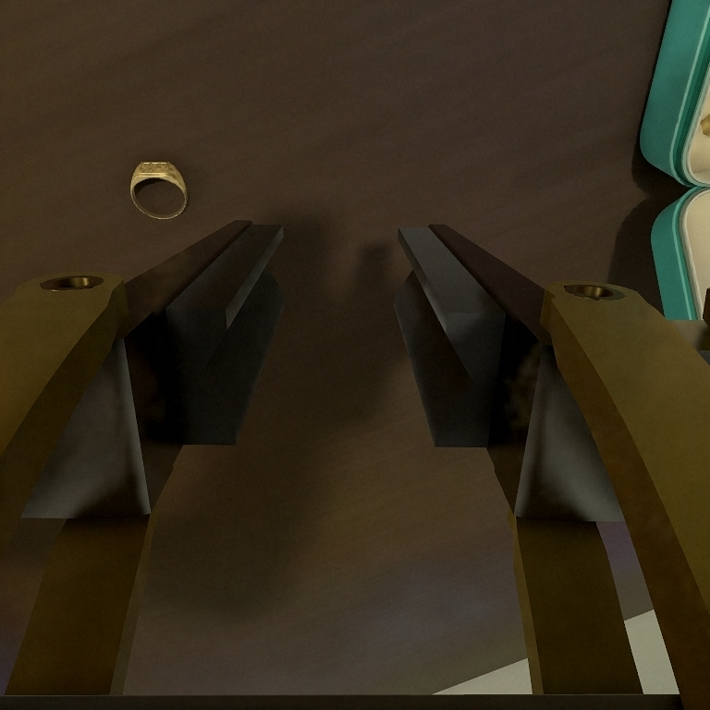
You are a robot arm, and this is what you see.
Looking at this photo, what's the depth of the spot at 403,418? 28.5 centimeters
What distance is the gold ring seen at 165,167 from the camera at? 18.5 centimeters
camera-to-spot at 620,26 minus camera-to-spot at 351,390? -7.7 centimeters
